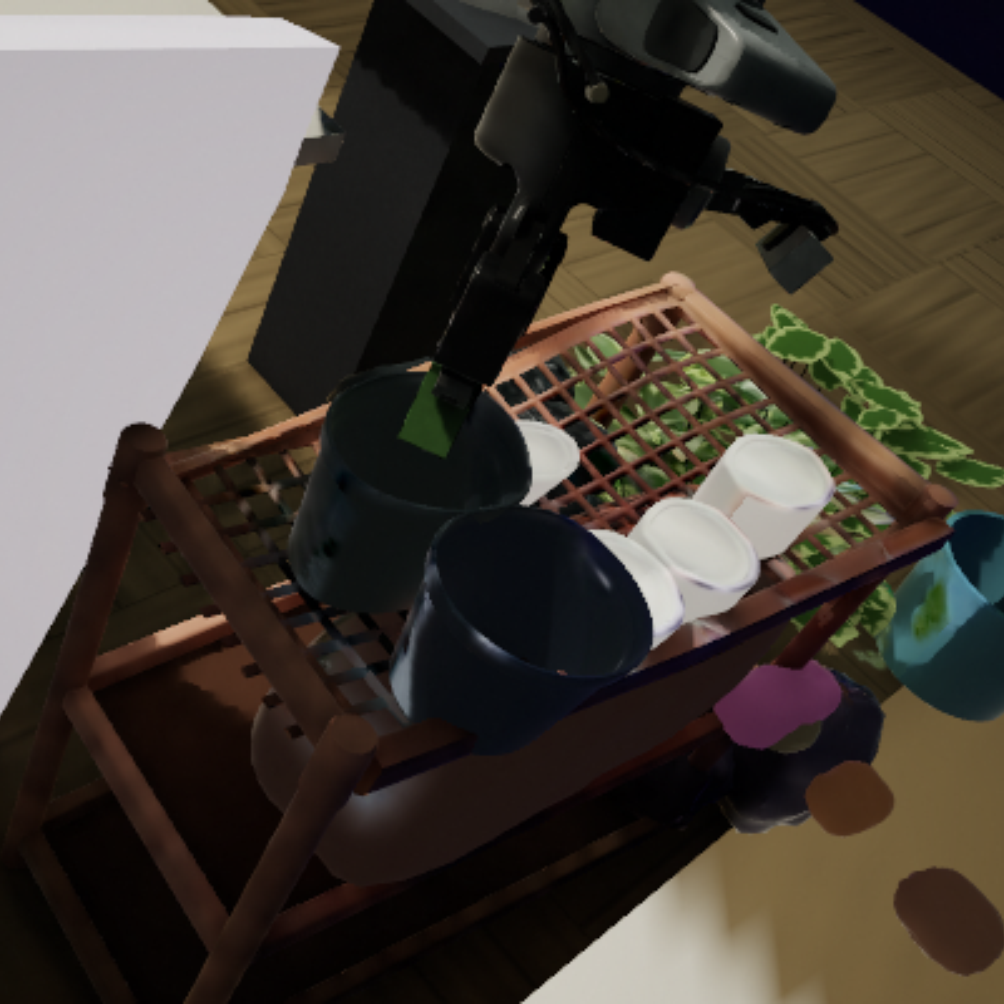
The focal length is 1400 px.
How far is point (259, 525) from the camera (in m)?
0.619
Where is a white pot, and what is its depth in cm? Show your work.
Position in the image: (714, 558)
Edge pixels: (664, 499), (732, 605)
Apparent span = sqrt((732 - 664)^2 + (605 - 499)^2) = 126 px
Real span ≈ 5.9 cm
Distance from the camera = focal length * real span / apparent span = 1400 * 5.9 / 126 = 65.6 cm
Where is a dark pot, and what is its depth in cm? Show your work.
Position in the image: (583, 603)
Edge pixels: (397, 698), (608, 547)
Apparent span = sqrt((608 - 397)^2 + (698 - 547)^2) = 259 px
Real span ≈ 10.7 cm
Distance from the camera = focal length * real span / apparent span = 1400 * 10.7 / 259 = 57.8 cm
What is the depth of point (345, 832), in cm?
61.9
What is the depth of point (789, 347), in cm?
108.5
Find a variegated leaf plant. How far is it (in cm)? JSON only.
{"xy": [902, 440], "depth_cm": 115.2}
